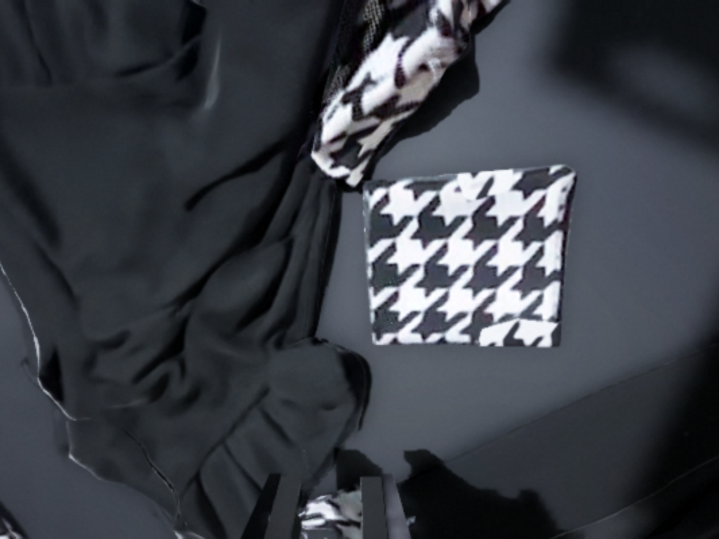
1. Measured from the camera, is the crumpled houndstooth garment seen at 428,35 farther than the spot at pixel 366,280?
no
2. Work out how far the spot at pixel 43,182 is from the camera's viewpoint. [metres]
0.231 meters
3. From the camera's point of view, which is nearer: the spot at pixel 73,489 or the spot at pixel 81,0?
the spot at pixel 81,0
